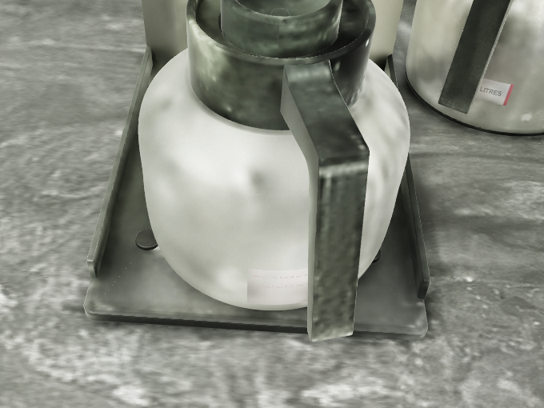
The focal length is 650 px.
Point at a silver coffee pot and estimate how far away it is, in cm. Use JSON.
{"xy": [242, 231], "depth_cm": 34.8}
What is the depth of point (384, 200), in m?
0.364
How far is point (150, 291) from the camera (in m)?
0.420
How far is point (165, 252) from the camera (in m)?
0.417
